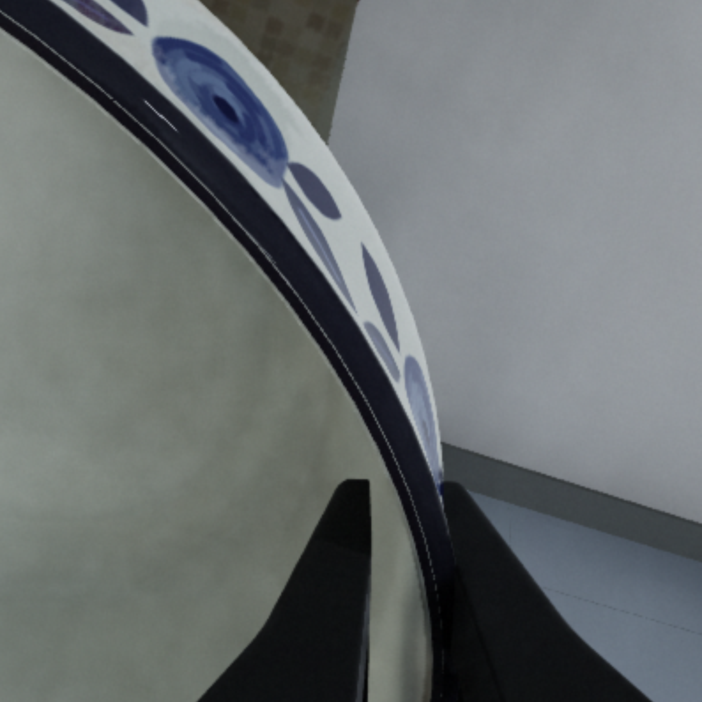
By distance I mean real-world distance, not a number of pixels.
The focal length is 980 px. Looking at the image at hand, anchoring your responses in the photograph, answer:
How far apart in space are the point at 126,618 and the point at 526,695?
11.8cm

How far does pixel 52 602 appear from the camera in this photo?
0.176 meters

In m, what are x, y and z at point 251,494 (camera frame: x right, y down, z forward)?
(-0.016, 0.023, 0.161)

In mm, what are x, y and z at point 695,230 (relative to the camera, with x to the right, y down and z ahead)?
(508, -177, 1434)

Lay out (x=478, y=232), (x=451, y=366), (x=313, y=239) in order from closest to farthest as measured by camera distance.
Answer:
(x=313, y=239) < (x=478, y=232) < (x=451, y=366)

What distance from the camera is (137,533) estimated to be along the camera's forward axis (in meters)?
0.173

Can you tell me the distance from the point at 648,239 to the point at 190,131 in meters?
1.465

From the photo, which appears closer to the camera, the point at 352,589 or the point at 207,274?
the point at 352,589

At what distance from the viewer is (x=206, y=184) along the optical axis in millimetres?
67

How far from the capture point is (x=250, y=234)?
68 millimetres

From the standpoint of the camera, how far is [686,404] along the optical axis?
1.655 metres

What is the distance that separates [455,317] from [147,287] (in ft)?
4.732

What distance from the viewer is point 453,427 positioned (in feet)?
5.696

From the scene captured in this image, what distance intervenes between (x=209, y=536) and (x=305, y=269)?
0.347 feet

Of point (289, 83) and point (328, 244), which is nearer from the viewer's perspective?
point (328, 244)

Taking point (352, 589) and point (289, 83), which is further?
point (289, 83)

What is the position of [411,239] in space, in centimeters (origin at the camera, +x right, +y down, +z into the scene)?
(9.2, -17.0, 148.5)

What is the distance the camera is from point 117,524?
17.4 cm

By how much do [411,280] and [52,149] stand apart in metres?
1.407

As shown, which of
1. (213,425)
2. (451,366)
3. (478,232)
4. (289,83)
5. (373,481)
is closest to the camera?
(373,481)

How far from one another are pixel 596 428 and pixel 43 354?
162.9cm

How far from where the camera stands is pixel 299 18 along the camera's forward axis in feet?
3.711

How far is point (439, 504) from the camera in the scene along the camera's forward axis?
8.2cm
